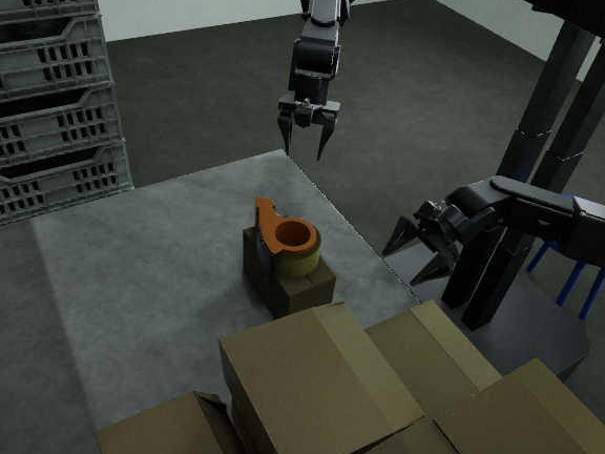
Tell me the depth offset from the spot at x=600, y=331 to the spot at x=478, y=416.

about -1.39 metres

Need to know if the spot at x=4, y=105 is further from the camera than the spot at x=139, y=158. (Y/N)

N

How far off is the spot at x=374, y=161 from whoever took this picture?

about 2.60 metres

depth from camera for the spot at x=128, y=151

about 2.50 metres

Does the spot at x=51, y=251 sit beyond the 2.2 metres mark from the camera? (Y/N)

N

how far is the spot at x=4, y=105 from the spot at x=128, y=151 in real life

about 1.29 metres

